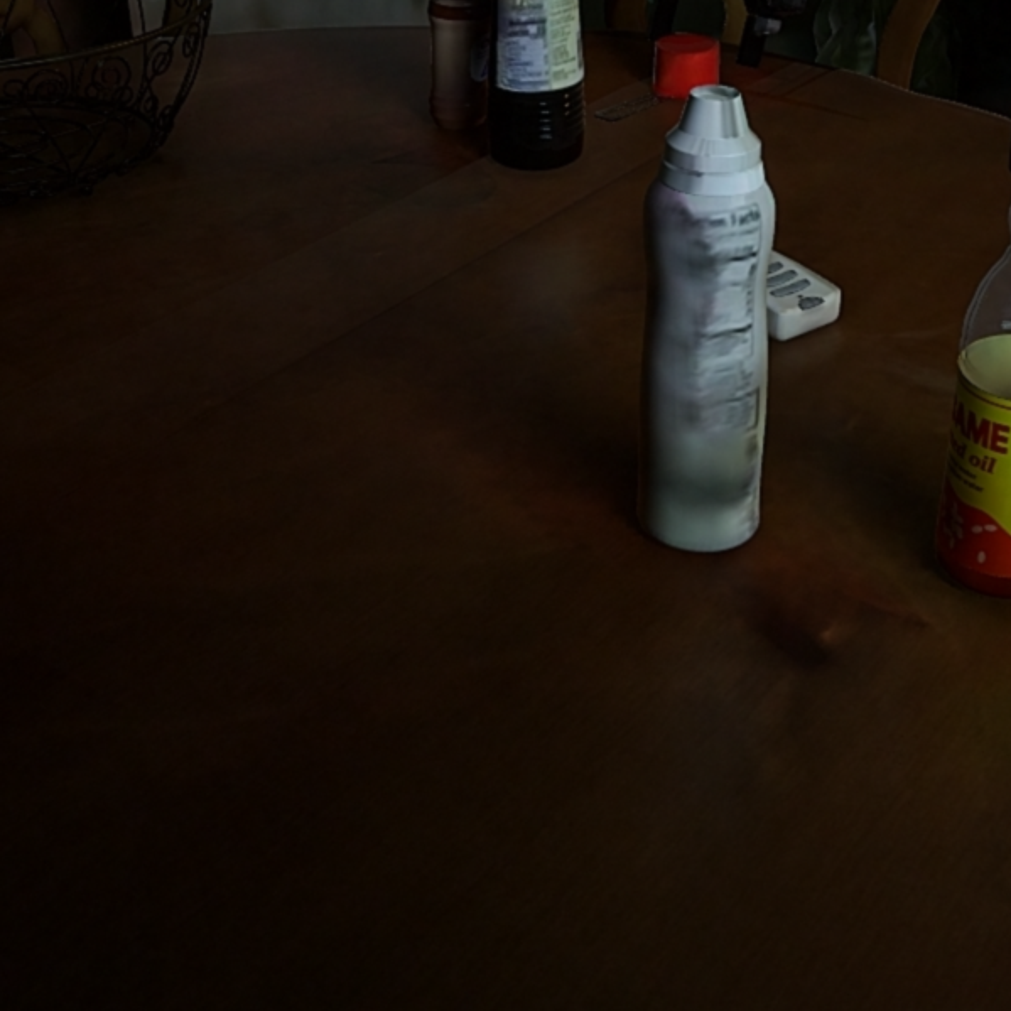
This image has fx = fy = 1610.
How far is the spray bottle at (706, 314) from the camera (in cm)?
71.0
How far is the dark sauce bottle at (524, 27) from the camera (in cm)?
106.7
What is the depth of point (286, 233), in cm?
101.6
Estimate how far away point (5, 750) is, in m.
0.610
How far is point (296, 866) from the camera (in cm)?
56.0
